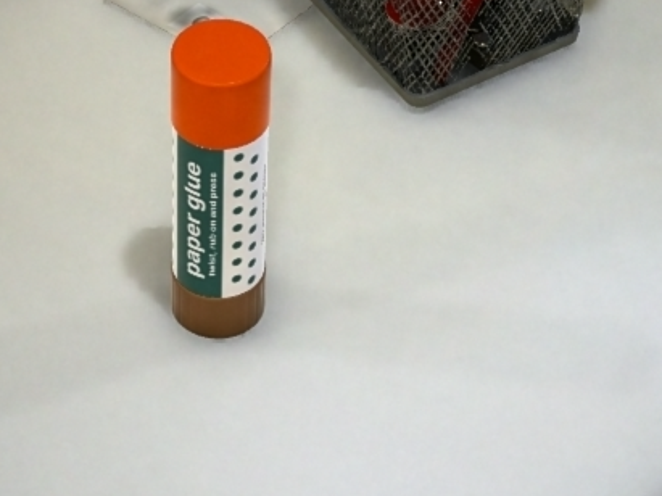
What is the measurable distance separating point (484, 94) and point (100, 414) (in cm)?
18.5

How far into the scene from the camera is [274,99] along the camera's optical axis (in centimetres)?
106.3

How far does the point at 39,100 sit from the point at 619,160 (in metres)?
0.188

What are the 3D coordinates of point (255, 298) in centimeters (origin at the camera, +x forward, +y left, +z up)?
(98.2, 2.3, -1.5)

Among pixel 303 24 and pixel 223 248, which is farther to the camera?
pixel 303 24

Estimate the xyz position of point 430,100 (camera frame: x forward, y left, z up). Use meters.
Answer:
(1.058, -0.032, 0.048)

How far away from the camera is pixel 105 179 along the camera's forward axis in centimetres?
103.4

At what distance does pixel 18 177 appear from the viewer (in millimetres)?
1033

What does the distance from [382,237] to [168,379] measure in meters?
0.089

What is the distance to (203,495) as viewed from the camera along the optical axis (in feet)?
3.099

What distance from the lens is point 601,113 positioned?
1.063m

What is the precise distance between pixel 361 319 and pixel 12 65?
0.158 metres

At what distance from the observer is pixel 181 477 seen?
0.949 meters

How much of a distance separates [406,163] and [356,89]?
38mm

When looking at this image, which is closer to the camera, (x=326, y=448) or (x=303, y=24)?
(x=326, y=448)

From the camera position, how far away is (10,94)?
1.060 metres

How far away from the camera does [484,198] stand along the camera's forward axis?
1.034 meters

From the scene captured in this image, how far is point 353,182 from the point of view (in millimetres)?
1037

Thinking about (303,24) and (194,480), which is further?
(303,24)

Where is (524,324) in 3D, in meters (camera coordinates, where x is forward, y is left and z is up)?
(0.996, -0.059, -0.023)

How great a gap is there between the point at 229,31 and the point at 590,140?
0.560 feet
